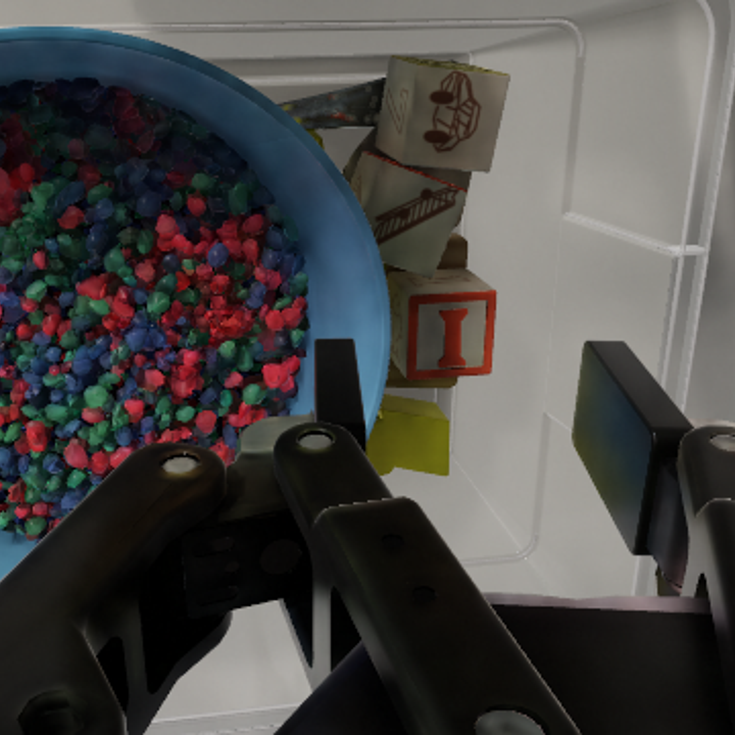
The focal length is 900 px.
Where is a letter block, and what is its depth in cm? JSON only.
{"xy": [439, 127], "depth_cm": 27.5}
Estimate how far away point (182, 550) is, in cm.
11.6
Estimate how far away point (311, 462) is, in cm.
11.7
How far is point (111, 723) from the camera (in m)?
0.078
